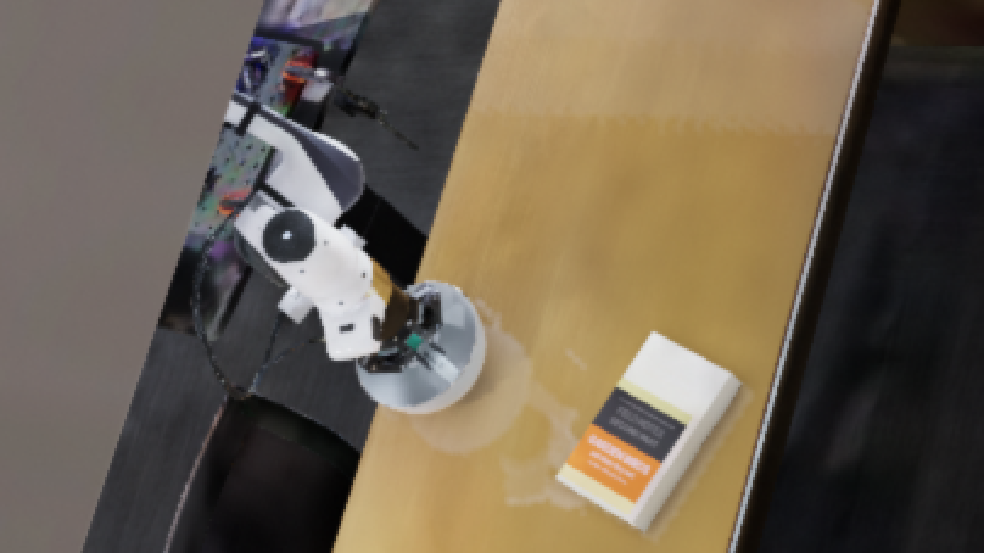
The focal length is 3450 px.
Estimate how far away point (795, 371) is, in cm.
418.7
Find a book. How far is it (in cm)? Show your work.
Position in the image: (627, 468)
Opposite edges: (599, 506), (699, 355)
Size in the image = √((699 - 599)² + (506 - 355)²) = 181 px
Real size ≈ 21.9 cm
Distance from the camera = focal length · real size / size in the image = 3450 · 21.9 / 181 = 417.4 cm
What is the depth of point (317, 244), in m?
4.085
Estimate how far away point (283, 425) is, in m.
4.390
